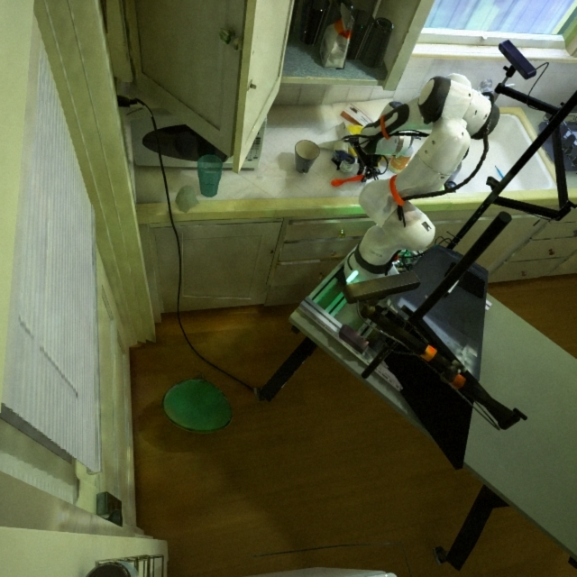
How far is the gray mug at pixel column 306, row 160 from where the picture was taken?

Approximately 1.78 m.

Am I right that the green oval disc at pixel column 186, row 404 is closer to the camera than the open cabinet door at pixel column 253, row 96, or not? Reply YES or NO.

NO.

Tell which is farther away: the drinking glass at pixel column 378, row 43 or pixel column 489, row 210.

Pixel column 489, row 210.

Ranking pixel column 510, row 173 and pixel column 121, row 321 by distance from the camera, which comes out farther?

Pixel column 121, row 321.

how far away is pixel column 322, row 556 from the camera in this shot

Approximately 2.06 m.

